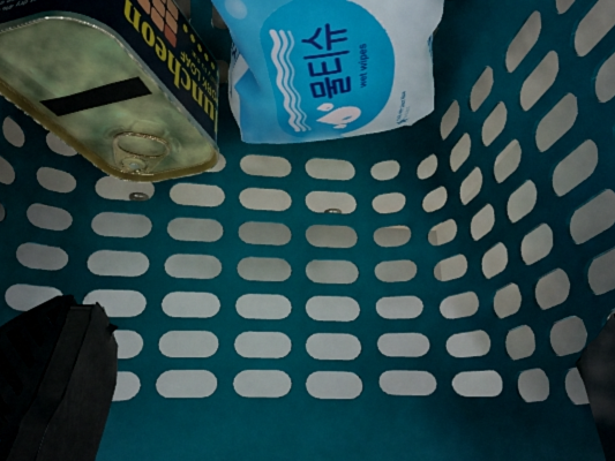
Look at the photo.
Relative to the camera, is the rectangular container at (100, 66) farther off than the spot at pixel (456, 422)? no
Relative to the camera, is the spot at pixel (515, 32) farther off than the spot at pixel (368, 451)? no
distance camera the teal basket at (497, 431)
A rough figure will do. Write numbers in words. twenty-five centimetres
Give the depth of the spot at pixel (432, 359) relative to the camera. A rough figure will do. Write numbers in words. twenty-seven centimetres
